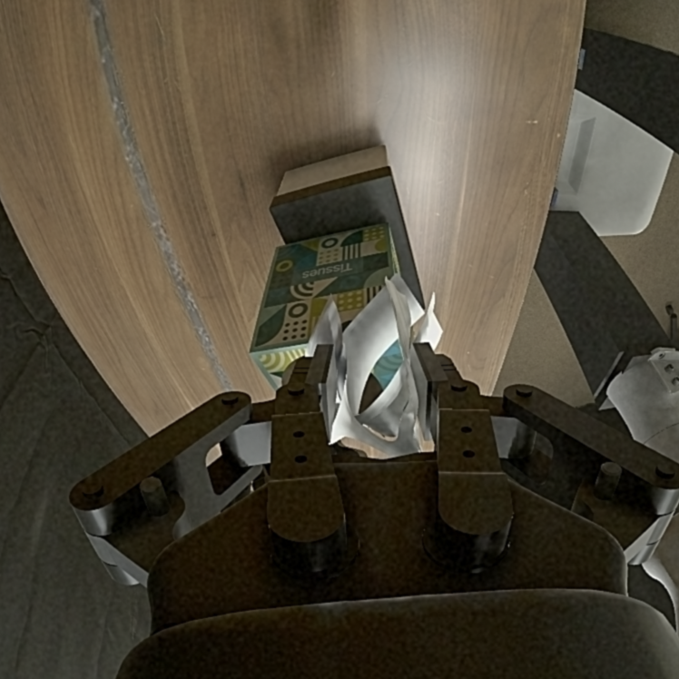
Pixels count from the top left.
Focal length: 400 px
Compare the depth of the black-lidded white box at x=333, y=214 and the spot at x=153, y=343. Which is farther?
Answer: the spot at x=153, y=343
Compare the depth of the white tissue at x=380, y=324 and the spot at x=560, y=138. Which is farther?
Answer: the spot at x=560, y=138
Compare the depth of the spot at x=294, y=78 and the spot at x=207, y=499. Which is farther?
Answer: the spot at x=294, y=78
